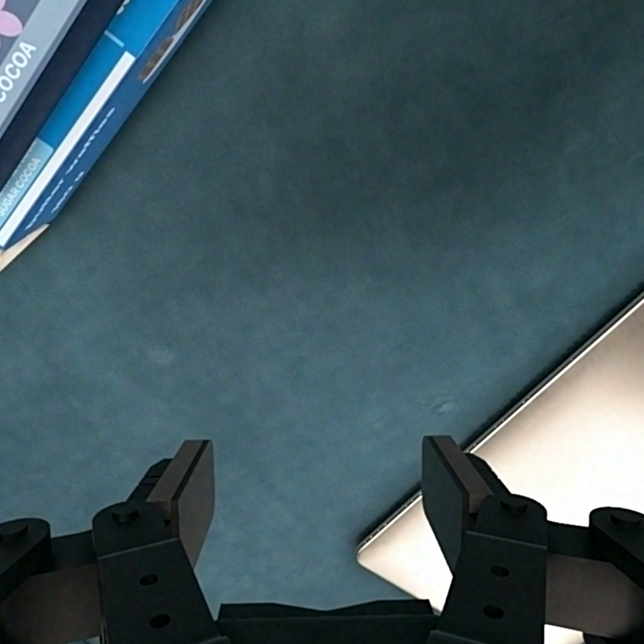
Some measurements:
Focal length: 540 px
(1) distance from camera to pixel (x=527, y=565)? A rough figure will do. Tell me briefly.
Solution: 8 cm from the camera.
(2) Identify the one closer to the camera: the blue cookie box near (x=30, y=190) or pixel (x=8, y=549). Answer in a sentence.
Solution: It looks like pixel (x=8, y=549) is nearer.
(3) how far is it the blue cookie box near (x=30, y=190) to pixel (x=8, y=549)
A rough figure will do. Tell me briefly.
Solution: About 16 cm, straight-line.
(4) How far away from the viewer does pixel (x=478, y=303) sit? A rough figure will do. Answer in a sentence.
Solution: I'd say 31 cm.
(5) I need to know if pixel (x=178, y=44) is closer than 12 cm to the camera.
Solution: No
